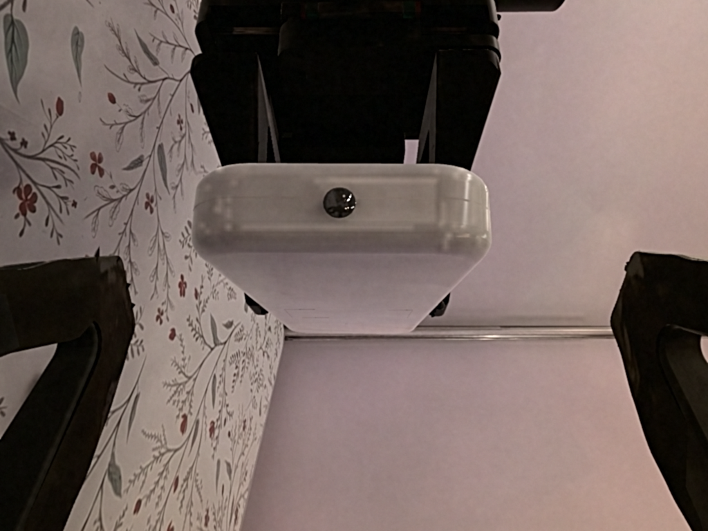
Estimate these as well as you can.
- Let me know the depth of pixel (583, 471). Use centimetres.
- Depth: 63.1 cm.
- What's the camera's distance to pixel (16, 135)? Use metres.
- I'd say 0.187 m.
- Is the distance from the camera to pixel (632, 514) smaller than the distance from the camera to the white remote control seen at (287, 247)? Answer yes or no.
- No.
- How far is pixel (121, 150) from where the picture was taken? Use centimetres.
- It's 27.1 cm away.
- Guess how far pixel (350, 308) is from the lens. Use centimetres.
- It's roughly 13.7 cm from the lens.
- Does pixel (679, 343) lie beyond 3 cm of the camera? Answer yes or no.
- Yes.
